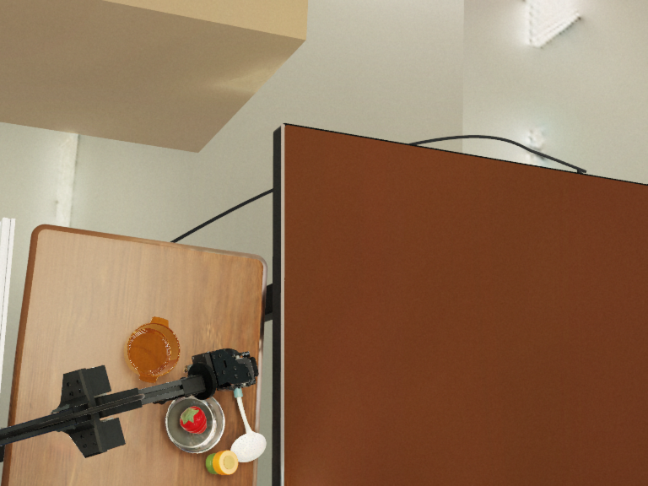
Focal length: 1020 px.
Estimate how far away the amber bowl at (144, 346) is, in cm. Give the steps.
True span ≈ 8.8 cm
Edges: (129, 367), (175, 334)
Apparent span = √((175 - 129)² + (367 - 334)²) = 57 px
Distance = focal length × true span / apparent span = 1020 × 8.8 / 57 = 157.5 cm
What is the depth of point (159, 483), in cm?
156.8
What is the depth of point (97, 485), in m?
1.54
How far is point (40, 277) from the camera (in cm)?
157.3
